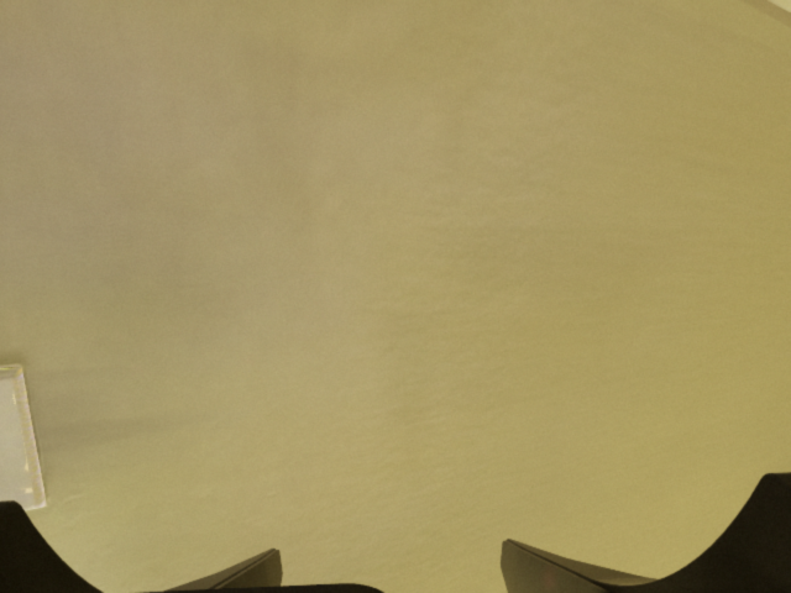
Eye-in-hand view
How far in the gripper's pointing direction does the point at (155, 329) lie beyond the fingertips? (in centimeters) Approximately 10.2 cm.
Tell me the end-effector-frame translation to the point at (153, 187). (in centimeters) Left by 10.5 cm / up by 10.6 cm / forward by 10.4 cm.
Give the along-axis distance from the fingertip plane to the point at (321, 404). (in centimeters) Approximately 13.7 cm.
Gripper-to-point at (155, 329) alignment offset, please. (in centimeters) Left by 11.6 cm / up by 3.6 cm.
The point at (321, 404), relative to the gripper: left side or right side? Left.
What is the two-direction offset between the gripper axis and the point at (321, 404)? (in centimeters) Left by 4.1 cm / down by 3.4 cm.
